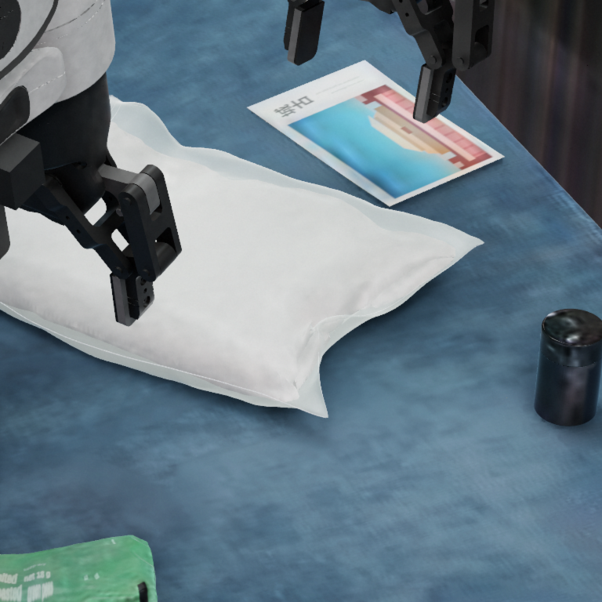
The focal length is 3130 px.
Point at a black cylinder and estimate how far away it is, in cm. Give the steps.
Location: (556, 393)
Edges: (535, 384), (598, 392)
Span in pixels = √((598 - 535)² + (392 - 384)²) = 64 px
Real span ≈ 3.5 cm
Distance from the camera = focal length · real span / span in pixels = 3130 · 3.5 / 64 = 171.2 cm
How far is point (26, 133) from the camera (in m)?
1.56
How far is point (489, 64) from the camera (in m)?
2.28
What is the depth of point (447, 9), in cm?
183.0
